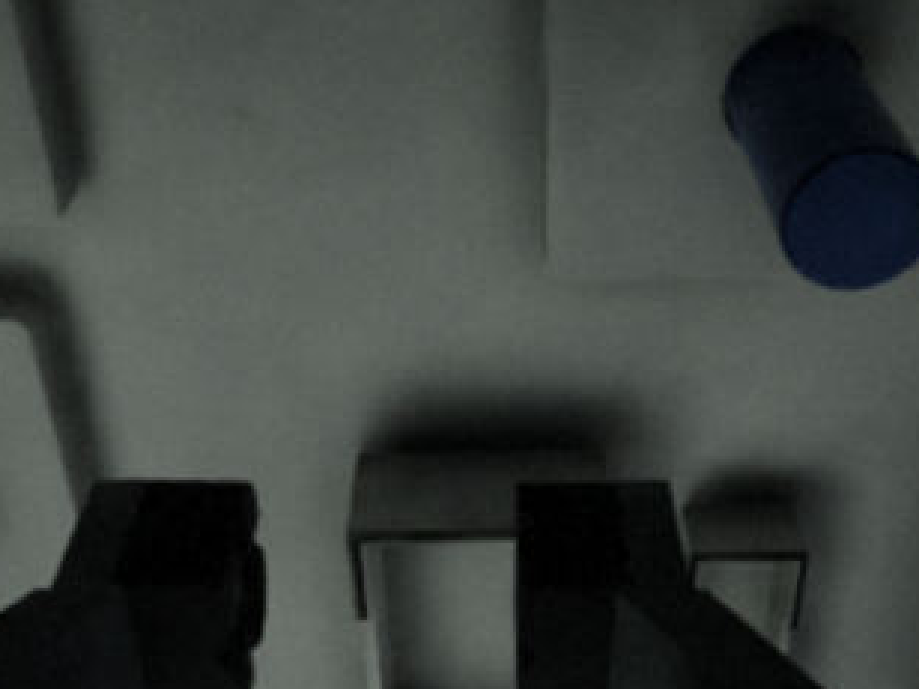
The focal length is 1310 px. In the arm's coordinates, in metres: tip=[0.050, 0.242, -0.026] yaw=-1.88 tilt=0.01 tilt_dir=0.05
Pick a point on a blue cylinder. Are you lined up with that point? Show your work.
Blue cylinder: at (801, 111)
Going straight down, the gripper lands at: (420, 226)
Error right in the picture ≈ 0.042 m
Error up in the picture ≈ 0.031 m
Picture right, in the arm's axes = (cos(yaw), sin(yaw)) = (cos(-1.88), sin(-1.88)) = (-0.304, -0.953)
Picture up, in the arm's axes = (-sin(yaw), cos(yaw)) = (0.953, -0.304)
Move = error right × picture right + error up × picture up = 0.042 × (-0.304, -0.953) + 0.031 × (0.953, -0.304) = (0.017, -0.049) m
Goal = tip + move = (0.050, 0.242) + (0.017, -0.049) = (0.067, 0.193) m
Distance to move = √(0.017² + (-0.049)²) = 0.052 m
Lined up (within 0.02 m)? 0.052 ≥ 0.02, so no
